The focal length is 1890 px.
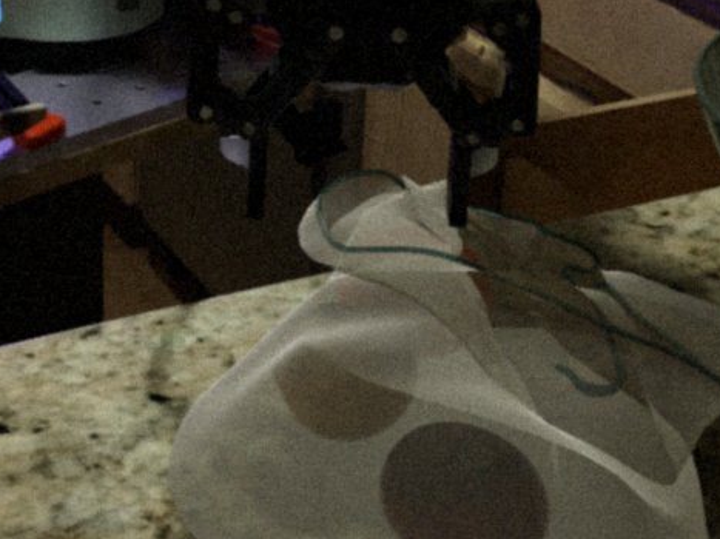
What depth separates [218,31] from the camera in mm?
759

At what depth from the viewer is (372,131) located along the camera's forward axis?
2.170 meters

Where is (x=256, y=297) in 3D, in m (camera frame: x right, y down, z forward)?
(-0.052, 0.014, 0.961)

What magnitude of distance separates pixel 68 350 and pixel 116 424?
69 millimetres

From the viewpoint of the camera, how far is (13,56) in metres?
1.321

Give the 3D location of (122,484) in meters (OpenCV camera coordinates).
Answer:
(-0.100, 0.090, 0.813)

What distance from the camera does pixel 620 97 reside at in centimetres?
170.9

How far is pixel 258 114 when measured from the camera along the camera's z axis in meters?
0.777

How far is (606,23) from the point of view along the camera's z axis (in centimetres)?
169.3

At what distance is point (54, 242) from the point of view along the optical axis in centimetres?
141.5

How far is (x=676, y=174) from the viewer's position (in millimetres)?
1421

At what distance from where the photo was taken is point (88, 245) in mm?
1442

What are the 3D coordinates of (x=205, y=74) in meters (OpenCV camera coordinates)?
(-0.063, -0.079, 0.768)
